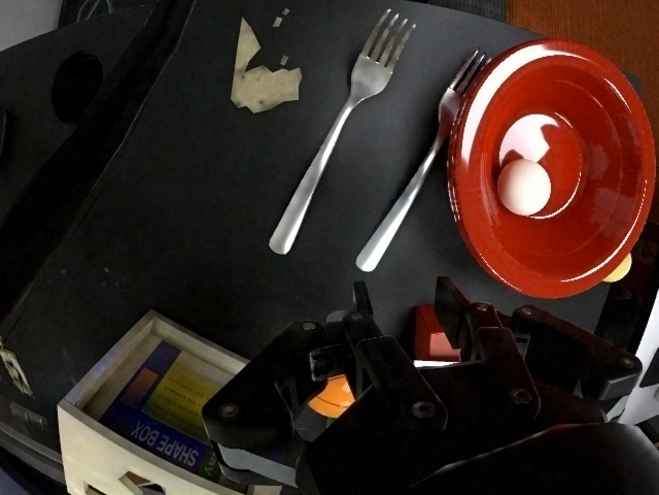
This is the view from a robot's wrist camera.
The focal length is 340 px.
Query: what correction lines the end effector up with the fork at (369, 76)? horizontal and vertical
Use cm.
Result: 1.1 cm to the left; 12.3 cm up
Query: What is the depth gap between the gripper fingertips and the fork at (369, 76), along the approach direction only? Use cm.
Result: 7.5 cm
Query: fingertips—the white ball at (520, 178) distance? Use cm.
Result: 11.4 cm
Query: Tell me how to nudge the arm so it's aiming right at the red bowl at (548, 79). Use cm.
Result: 10.9 cm to the right; 13.0 cm up
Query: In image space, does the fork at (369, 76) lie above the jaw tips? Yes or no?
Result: yes
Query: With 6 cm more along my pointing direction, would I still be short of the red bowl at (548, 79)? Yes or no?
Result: no
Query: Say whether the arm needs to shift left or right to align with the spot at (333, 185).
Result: left
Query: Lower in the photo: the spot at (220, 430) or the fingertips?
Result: the spot at (220, 430)
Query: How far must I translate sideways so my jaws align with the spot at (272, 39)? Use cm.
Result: 7.8 cm to the left
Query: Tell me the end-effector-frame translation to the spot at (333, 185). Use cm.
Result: 3.5 cm to the left; 4.7 cm up; 8.6 cm forward
